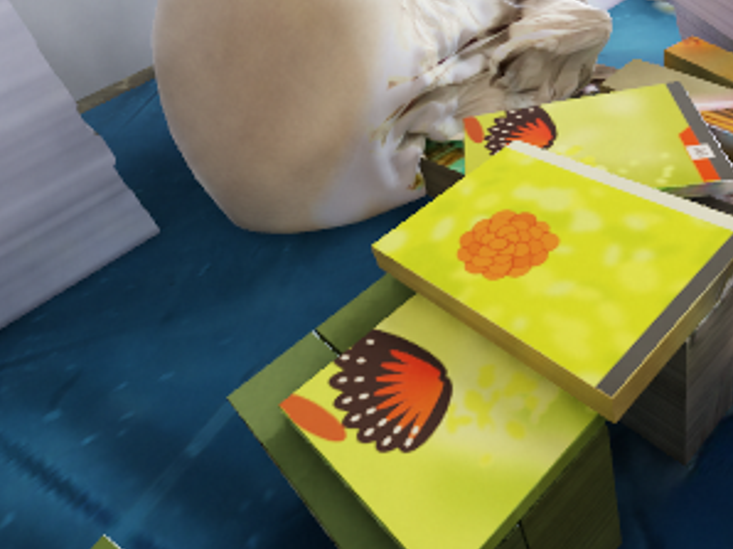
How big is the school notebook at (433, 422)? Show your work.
Actual span ≈ 12.8 cm
Endpoints: (362, 504), (500, 347)
Span in pixels = √((500 − 362)² + (504 − 347)²) = 209 px
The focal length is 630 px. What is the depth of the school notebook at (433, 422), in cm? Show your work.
Distance from the camera = focal length × actual span / span in pixels = 630 × 12.8 / 209 = 38.6 cm
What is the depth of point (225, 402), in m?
0.667
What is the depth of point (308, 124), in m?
0.767
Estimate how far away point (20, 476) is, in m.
0.648
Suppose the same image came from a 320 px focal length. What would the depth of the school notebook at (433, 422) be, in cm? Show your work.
Distance from the camera = focal length × actual span / span in pixels = 320 × 12.8 / 209 = 19.6 cm
